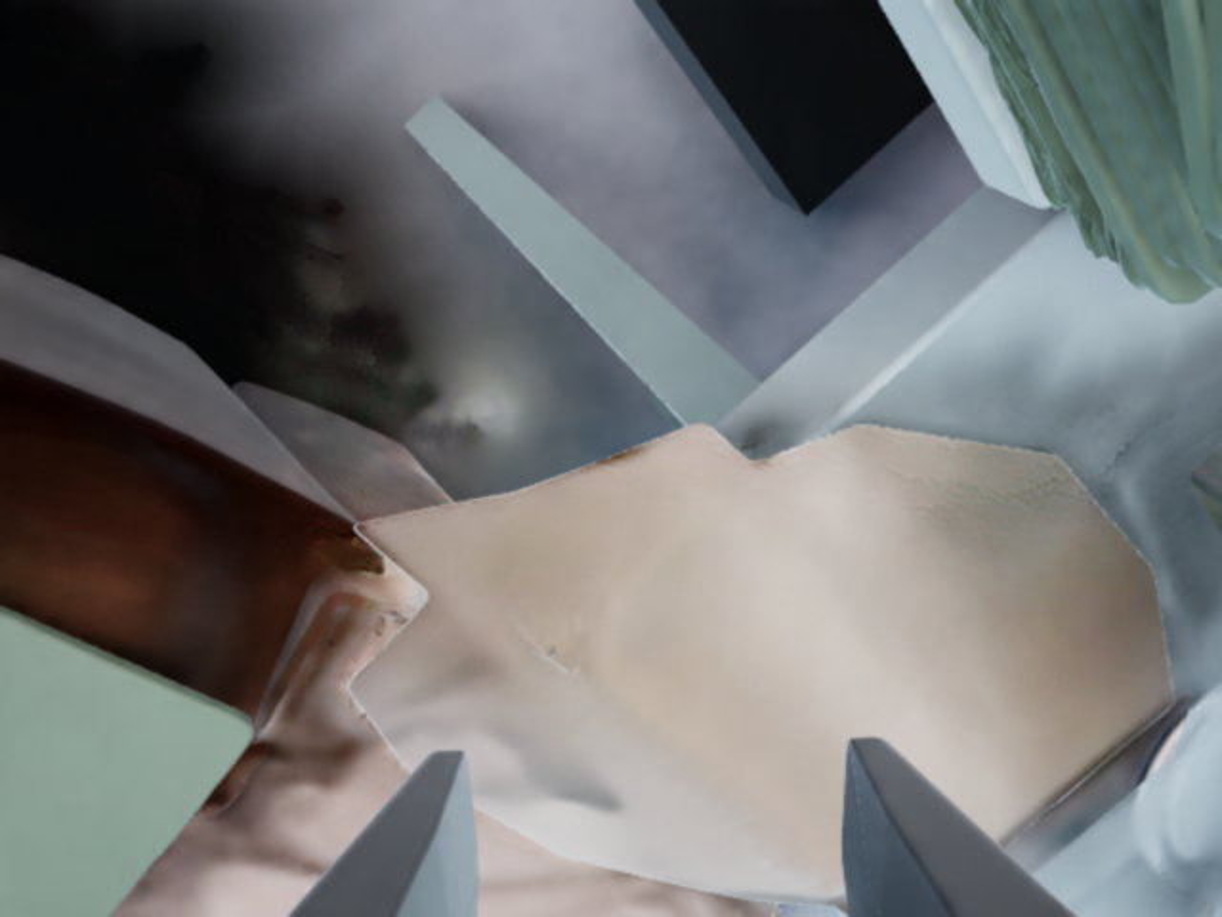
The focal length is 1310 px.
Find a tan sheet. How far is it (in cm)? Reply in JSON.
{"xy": [604, 684], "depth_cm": 41.7}
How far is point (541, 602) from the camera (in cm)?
42.3
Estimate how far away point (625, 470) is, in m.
0.40
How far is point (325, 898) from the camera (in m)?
0.08
